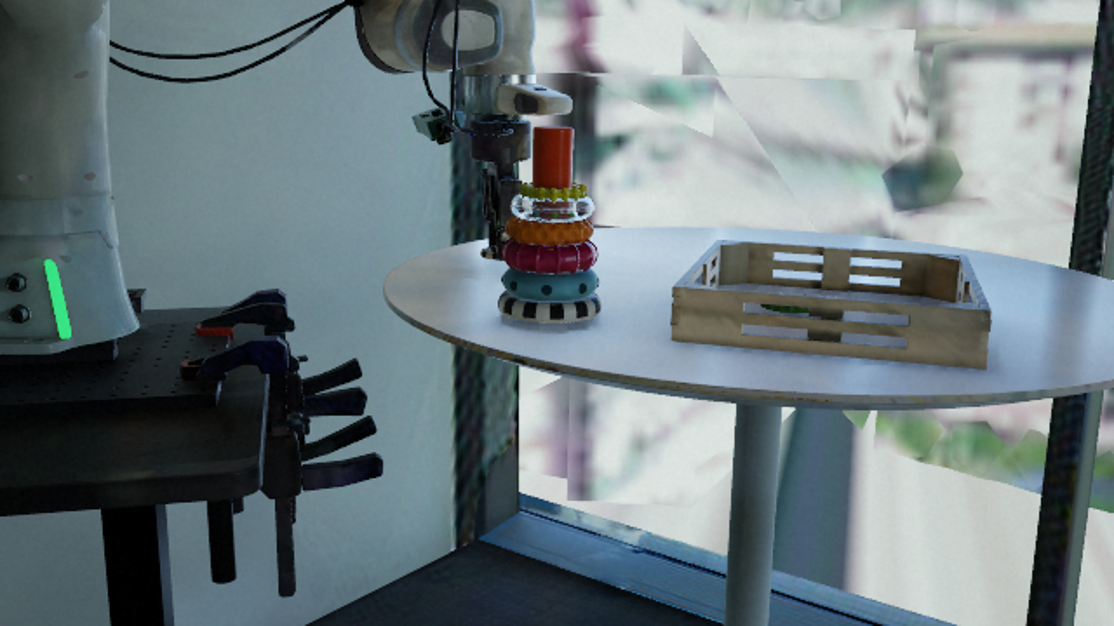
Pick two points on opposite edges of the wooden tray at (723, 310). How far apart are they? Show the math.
Real size ≈ 28.2 cm
Opposite edges: (673, 285), (991, 313)
Apparent size = √((991 - 673)² + (313 - 285)²) = 319 px
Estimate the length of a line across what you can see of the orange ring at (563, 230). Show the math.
Real size ≈ 8.8 cm
Opposite edges: (505, 229), (593, 233)
Apparent size = √((593 - 505)² + (233 - 229)²) = 88 px
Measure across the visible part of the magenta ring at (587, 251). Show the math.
Real size ≈ 9.3 cm
Opposite edges: (503, 256), (596, 258)
Apparent size = √((596 - 503)² + (258 - 256)²) = 93 px
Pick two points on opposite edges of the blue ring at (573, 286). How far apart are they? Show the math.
Real size ≈ 9.5 cm
Opposite edges: (503, 284), (598, 284)
Apparent size = 598 - 503 = 95 px
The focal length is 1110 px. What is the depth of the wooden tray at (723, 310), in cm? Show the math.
Distance = focal length × real size / apparent size = 1110 × 28.2 / 319 = 98.1 cm
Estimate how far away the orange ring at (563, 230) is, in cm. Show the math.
Distance = focal length × real size / apparent size = 1110 × 8.8 / 88 = 111.0 cm
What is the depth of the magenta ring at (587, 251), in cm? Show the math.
Distance = focal length × real size / apparent size = 1110 × 9.3 / 93 = 111.0 cm
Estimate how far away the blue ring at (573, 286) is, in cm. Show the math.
Distance = focal length × real size / apparent size = 1110 × 9.5 / 95 = 111.0 cm
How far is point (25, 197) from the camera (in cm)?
103.0
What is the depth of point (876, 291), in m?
1.275
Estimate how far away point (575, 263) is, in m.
1.088
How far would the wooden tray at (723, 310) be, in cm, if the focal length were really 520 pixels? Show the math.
Distance = focal length × real size / apparent size = 520 × 28.2 / 319 = 46.0 cm
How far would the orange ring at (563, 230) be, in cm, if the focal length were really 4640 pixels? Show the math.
Distance = focal length × real size / apparent size = 4640 × 8.8 / 88 = 464.0 cm
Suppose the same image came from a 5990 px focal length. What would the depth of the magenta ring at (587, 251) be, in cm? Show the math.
Distance = focal length × real size / apparent size = 5990 × 9.3 / 93 = 599.0 cm
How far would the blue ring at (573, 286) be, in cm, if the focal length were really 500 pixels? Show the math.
Distance = focal length × real size / apparent size = 500 × 9.5 / 95 = 50.0 cm
